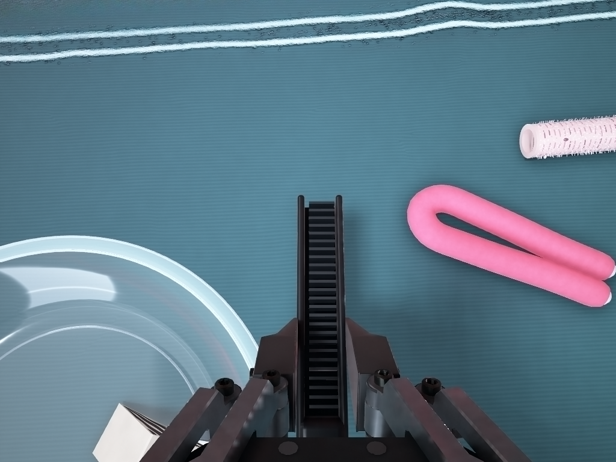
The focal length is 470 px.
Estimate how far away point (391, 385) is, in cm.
12.1
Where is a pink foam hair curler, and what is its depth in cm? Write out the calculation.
Pixel: (561, 260)
Opposite edges: (408, 206), (609, 277)
Size in the image = sqrt((609 - 408)^2 + (277 - 206)^2) = 213 px
Actual size: about 12.1 cm
Distance = focal length * actual size / size in the image = 470 * 12.1 / 213 = 26.7 cm
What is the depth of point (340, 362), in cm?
19.0
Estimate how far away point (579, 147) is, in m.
0.29
